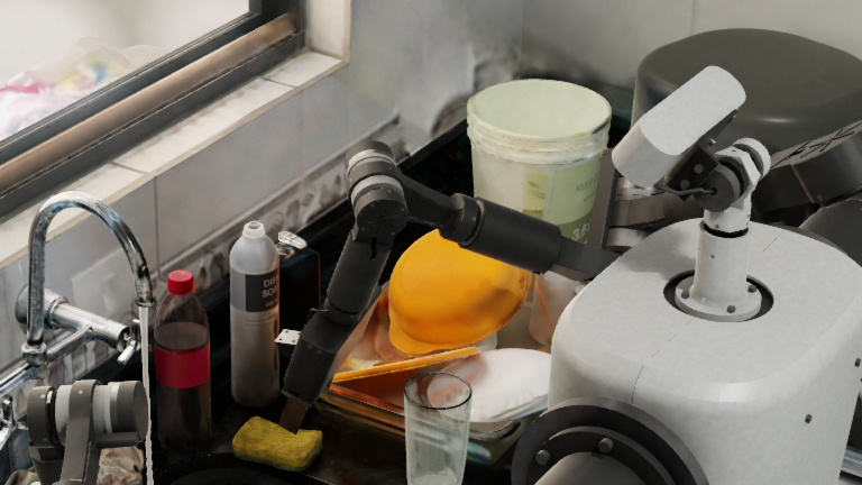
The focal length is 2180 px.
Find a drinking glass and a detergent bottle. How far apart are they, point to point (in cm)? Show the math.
Drinking glass: pixel (432, 428), depth ≈ 241.2 cm
Detergent bottle: pixel (263, 328), depth ≈ 257.6 cm
Difference across the image ≈ 22.5 cm
Depth difference = 257.6 - 241.2 = 16.4 cm
Total distance = √(difference across the image² + depth difference²) = √(22.5² + 16.4²) = 27.8 cm
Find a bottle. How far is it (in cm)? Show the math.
Location: (175, 373)
Edge pixels: (156, 371), (209, 370)
Apparent span = √((209 - 156)² + (371 - 370)²) = 53 px
Actual span ≈ 6.1 cm
Depth = focal length × actual span / apparent span = 2180 × 6.1 / 53 = 250.9 cm
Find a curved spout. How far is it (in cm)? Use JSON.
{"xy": [141, 271], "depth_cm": 211.6}
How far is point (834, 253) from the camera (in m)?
1.888
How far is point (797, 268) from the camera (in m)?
1.861
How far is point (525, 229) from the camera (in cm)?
240.1
